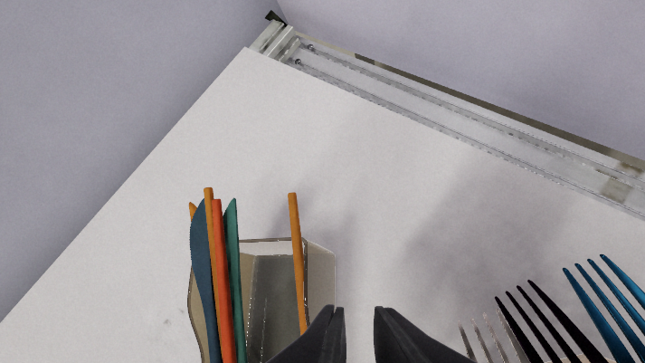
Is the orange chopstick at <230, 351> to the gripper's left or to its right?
Left
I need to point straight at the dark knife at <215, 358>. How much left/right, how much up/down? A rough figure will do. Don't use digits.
Left by nine centimetres and down by eight centimetres
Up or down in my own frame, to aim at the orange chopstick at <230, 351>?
Down
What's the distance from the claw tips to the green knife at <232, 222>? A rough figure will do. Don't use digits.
Ten centimetres
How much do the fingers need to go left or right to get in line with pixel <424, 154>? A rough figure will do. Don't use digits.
Right by six centimetres
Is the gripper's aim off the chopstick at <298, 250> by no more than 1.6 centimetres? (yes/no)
No
